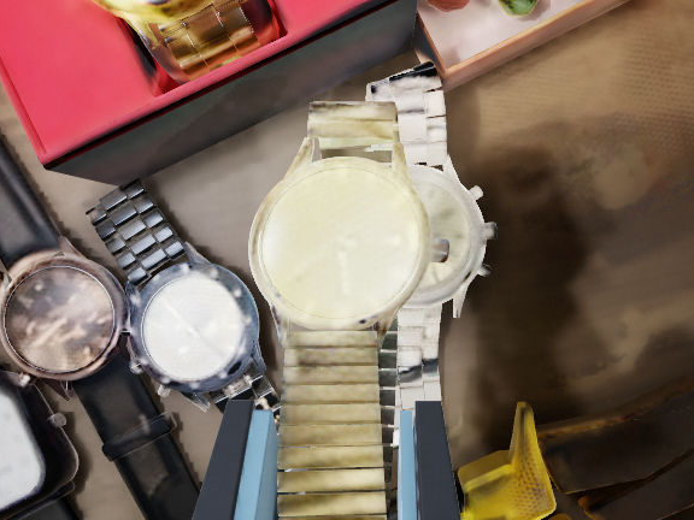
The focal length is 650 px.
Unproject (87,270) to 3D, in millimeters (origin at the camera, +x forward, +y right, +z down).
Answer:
(205, -80, 3)

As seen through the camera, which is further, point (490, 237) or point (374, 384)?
point (490, 237)

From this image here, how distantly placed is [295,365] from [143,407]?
0.108 m

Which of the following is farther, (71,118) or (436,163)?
(436,163)

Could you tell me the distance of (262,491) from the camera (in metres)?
0.095

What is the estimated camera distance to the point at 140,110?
6.38 inches

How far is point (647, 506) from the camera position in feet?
0.620

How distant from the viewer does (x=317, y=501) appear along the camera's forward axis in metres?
0.106

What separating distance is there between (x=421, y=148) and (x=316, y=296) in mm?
81

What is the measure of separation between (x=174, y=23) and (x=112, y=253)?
8.1 cm

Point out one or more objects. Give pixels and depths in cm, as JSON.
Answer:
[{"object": "rose gold watch", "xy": [69, 343], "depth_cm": 20.5}, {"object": "gold stretch band watch", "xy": [359, 275], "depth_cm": 12.4}, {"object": "steel watch", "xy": [203, 348], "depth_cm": 20.0}]

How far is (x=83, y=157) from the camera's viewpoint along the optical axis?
6.62 inches

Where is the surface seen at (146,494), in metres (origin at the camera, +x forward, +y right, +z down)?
(0.209, -0.063, 0.074)

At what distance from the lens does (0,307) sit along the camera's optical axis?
0.676 feet

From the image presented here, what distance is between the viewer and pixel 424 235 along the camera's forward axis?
124mm

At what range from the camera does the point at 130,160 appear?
0.619 ft

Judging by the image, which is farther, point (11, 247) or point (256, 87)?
point (11, 247)

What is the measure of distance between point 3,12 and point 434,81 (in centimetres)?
11.2
